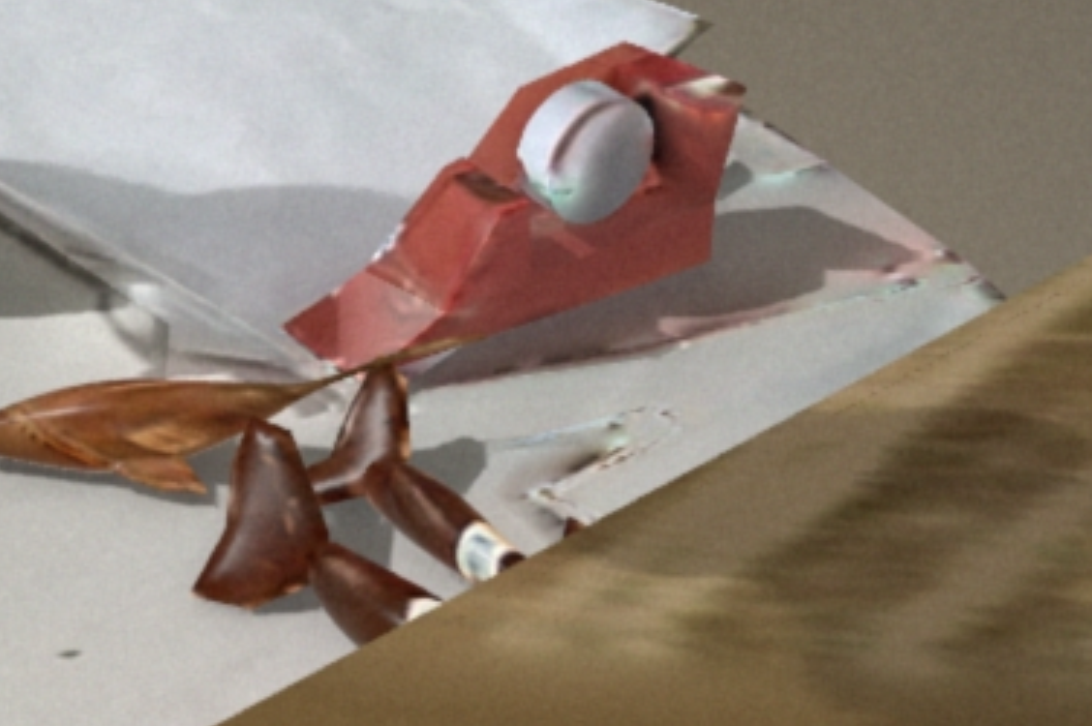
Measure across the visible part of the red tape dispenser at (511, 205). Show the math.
Actual size ≈ 9.2 cm
Endpoints: (486, 134), (550, 316)
Apparent size = √((550 − 486)² + (316 − 134)²) = 193 px
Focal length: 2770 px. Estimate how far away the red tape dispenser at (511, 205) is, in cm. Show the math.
Depth = focal length × actual size / apparent size = 2770 × 9.2 / 193 = 132.0 cm
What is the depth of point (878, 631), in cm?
71.8
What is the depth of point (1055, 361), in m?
0.83
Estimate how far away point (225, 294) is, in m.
1.32
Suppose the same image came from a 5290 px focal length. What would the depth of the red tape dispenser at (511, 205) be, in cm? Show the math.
Depth = focal length × actual size / apparent size = 5290 × 9.2 / 193 = 252.2 cm
